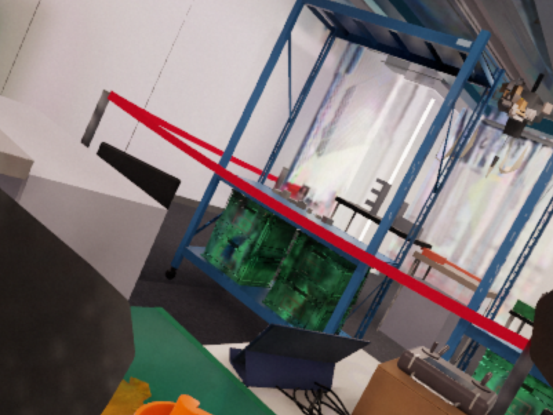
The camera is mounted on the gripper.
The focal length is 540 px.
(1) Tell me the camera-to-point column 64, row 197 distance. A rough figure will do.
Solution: approximately 169 cm
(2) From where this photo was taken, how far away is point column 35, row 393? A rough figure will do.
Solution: approximately 7 cm
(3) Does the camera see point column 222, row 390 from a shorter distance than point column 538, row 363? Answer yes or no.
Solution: no
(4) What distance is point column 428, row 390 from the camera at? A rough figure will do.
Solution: approximately 100 cm
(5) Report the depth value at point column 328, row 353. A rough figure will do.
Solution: approximately 104 cm
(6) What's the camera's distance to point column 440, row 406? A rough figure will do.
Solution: approximately 95 cm
